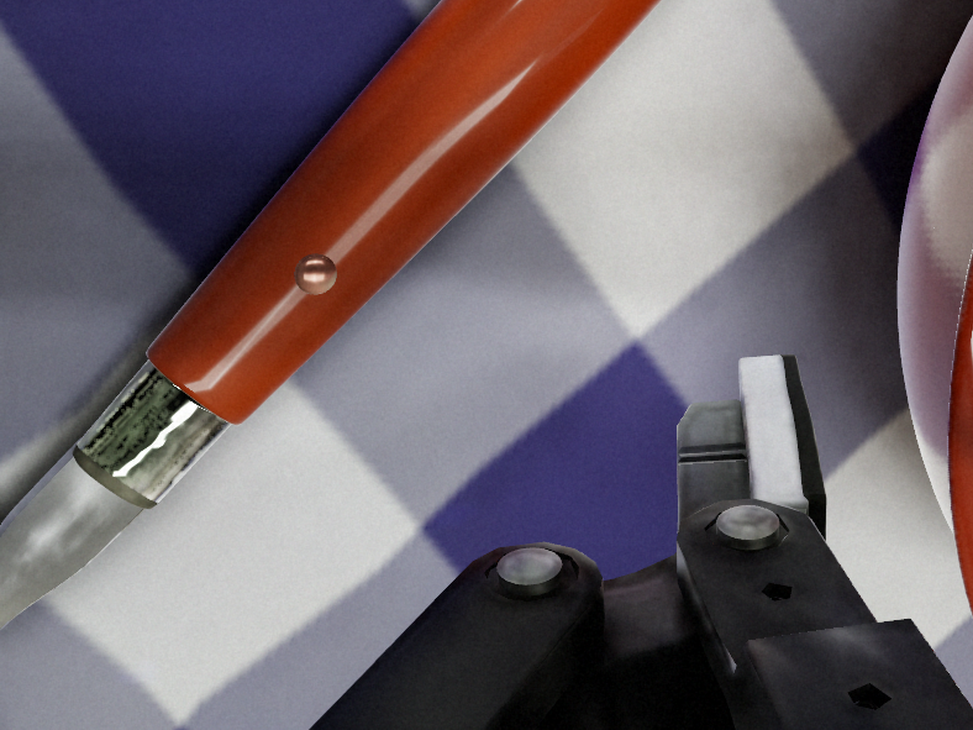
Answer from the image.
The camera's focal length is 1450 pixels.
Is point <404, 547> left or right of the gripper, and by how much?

Left by 2.7 in.

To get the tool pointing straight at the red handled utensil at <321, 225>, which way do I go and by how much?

Left by 2.9 in, up by 0.8 in.

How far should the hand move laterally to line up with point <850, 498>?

Left by 0.1 in.

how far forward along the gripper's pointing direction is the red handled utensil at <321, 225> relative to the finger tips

0.3 in.

